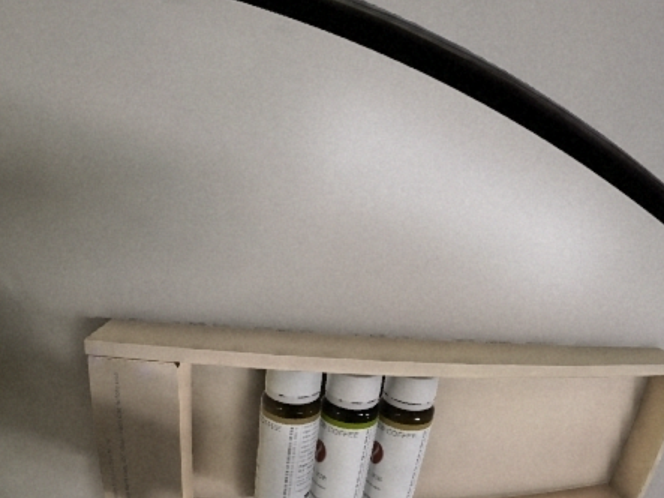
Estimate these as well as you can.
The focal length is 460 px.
**Question:** Find the distance between the surface at (483,65) and the camera. Use mm.
**Answer:** around 181 mm

**Question:** Check the photo: how much farther is the surface at (324,24) than the surface at (182,368) in mm?
**Answer:** around 109 mm

**Question:** How far is the white bottle seen at (285,458) to the surface at (483,65) in mm?
**Answer:** around 180 mm

**Question:** Find out if the white bottle seen at (285,458) is farther than 200 mm from the camera
True or false?
**Answer:** false

